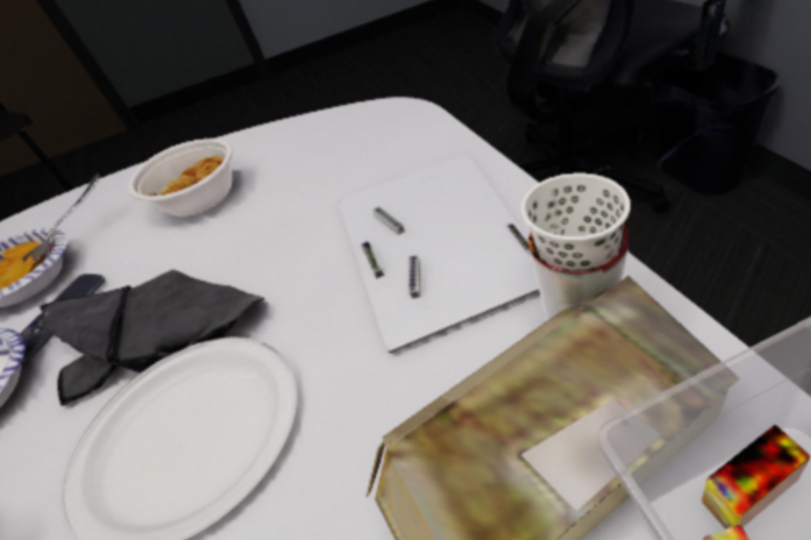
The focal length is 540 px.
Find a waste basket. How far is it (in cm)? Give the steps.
Location: (705, 102)
Edge pixels: (651, 97), (756, 139)
Size in pixels = √((756 − 651)² + (139 − 97)²) = 113 px
Real size ≈ 34.6 cm
Depth = focal length × real size / size in pixels = 540 × 34.6 / 113 = 165.3 cm
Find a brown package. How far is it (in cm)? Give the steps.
Location: (519, 447)
Edge pixels: (474, 372), (603, 518)
Size in pixels = √((603 − 474)² + (518 − 372)²) = 195 px
Real size ≈ 14.4 cm
Depth = focal length × real size / size in pixels = 540 × 14.4 / 195 = 39.9 cm
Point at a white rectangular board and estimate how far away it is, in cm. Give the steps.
Location: (491, 270)
Edge pixels: (362, 277), (513, 221)
Size in pixels = √((513 − 362)² + (277 − 221)²) = 161 px
Real size ≈ 19.3 cm
Depth = focal length × real size / size in pixels = 540 × 19.3 / 161 = 64.7 cm
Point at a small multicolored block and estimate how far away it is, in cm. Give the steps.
Location: (754, 478)
Edge pixels: (712, 513), (796, 442)
Size in pixels = √((796 − 712)² + (513 − 442)²) = 110 px
Real size ≈ 7.9 cm
Depth = focal length × real size / size in pixels = 540 × 7.9 / 110 = 38.8 cm
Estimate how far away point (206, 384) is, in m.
0.573
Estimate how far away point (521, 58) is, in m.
1.536
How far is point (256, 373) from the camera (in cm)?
57.1
